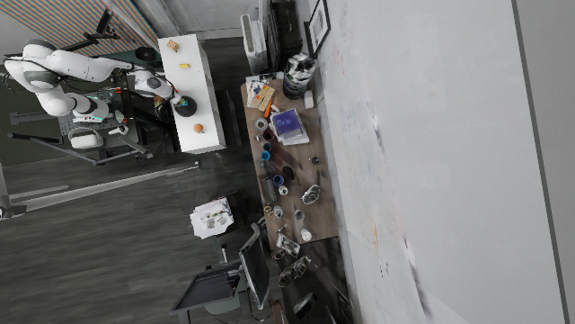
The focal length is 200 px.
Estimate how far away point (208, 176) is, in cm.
243.3
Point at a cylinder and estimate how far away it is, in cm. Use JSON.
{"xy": [308, 68], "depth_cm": 139.0}
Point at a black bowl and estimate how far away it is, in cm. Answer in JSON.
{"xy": [187, 112], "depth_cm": 155.7}
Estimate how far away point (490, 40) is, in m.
0.472
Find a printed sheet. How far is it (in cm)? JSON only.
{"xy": [208, 218], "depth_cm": 176.5}
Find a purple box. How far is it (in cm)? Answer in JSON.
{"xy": [282, 120], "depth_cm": 152.2}
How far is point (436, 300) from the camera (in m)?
0.784
